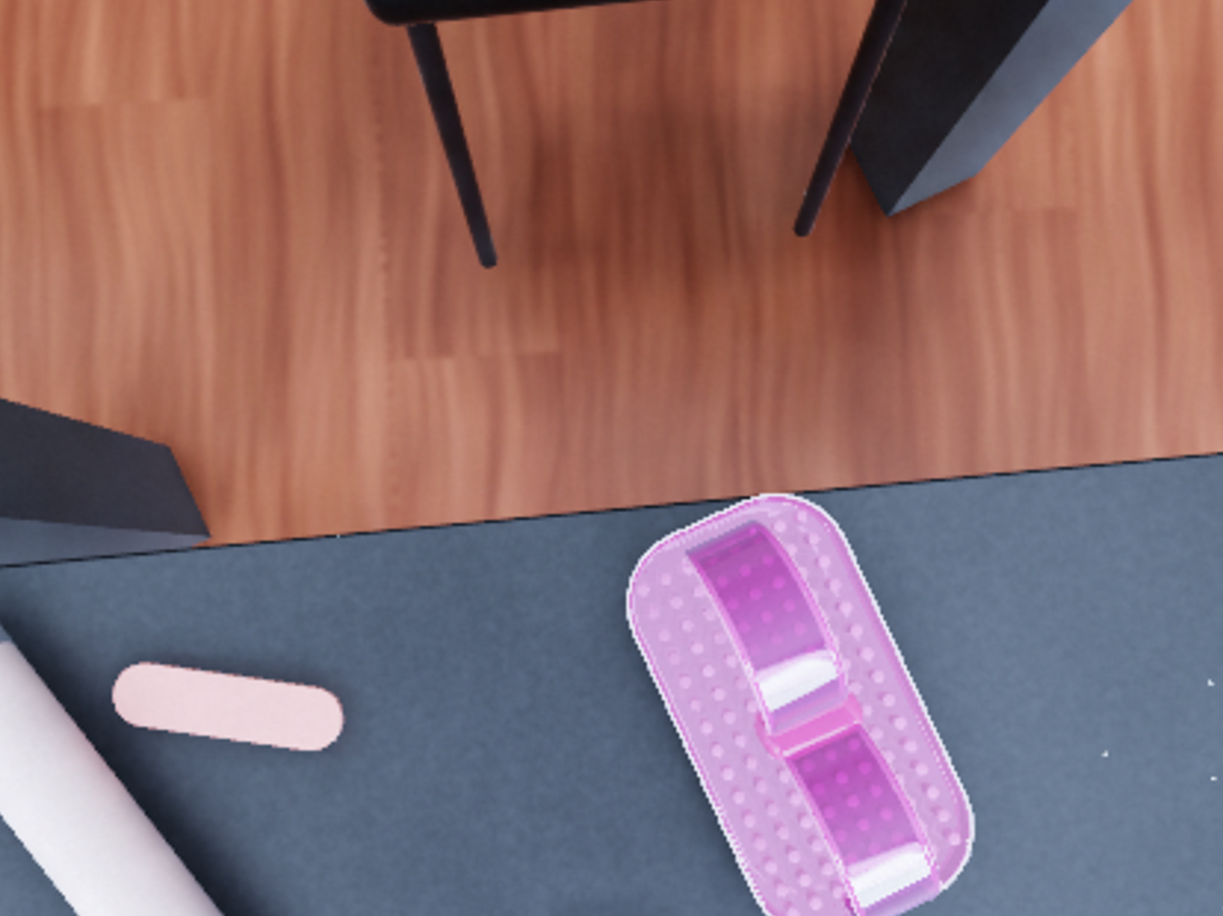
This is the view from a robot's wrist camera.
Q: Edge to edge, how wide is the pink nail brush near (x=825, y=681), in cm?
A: 4 cm wide.
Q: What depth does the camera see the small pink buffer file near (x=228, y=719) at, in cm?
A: About 17 cm.
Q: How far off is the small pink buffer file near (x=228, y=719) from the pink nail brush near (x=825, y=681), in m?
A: 0.12 m
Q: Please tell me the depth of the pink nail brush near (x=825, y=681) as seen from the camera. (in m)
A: Close to 0.14 m.
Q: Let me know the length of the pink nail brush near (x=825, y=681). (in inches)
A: I'd put the pink nail brush near (x=825, y=681) at 3 in.
